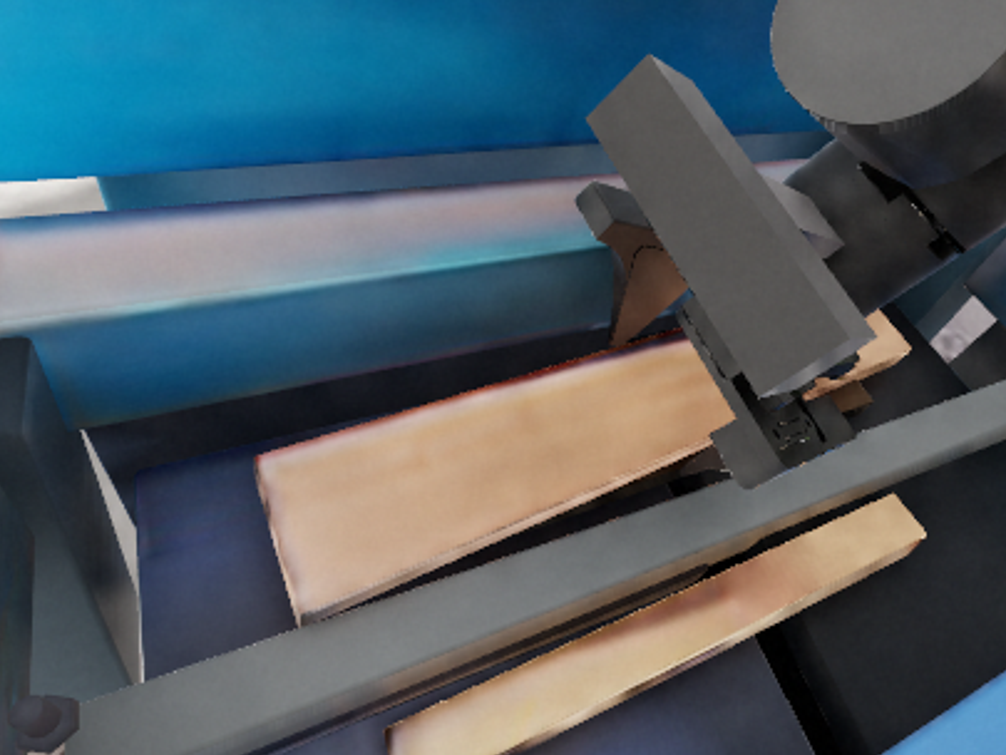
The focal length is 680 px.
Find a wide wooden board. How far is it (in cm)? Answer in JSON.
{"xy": [470, 445], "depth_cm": 28.4}
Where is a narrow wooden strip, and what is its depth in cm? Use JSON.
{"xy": [634, 644], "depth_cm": 26.6}
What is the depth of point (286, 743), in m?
0.235
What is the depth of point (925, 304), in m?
0.512
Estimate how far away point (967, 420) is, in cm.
38.2
